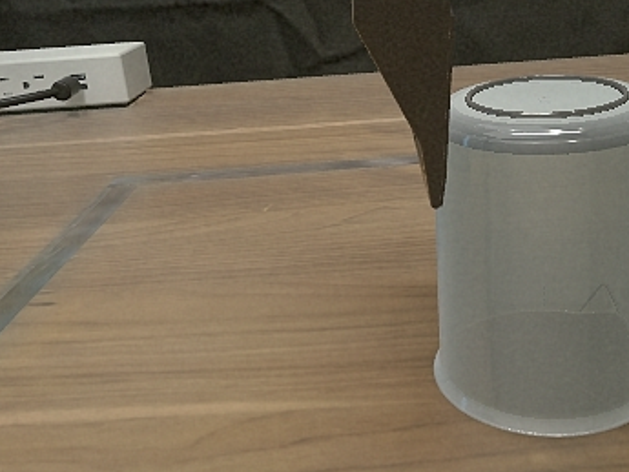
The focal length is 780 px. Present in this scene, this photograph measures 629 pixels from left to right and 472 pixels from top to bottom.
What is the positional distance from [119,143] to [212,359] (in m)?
0.33

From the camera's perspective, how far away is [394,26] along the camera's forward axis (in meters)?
0.17

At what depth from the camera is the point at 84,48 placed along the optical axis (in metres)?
0.73

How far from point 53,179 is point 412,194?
9.48 inches

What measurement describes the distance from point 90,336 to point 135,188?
17.9 centimetres

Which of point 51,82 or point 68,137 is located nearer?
point 68,137

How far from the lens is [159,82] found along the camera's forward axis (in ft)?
2.75

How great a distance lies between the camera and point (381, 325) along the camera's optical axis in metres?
0.30

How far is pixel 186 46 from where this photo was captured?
2.694 feet

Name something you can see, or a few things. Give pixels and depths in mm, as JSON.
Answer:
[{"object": "measuring cup", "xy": [564, 181], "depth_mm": 201}, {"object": "white box", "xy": [50, 68], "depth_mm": 687}]

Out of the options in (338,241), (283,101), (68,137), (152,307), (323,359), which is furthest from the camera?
(283,101)

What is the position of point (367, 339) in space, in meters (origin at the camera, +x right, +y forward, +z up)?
(0.020, 0.294, -0.039)

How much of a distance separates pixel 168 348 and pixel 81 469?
0.220 ft

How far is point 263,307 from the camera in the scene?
328mm

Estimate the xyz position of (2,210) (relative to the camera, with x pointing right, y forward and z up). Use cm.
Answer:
(-18.1, 47.6, 1.5)

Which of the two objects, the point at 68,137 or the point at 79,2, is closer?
the point at 68,137

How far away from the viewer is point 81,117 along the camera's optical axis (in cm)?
67.6

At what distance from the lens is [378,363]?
10.97 inches
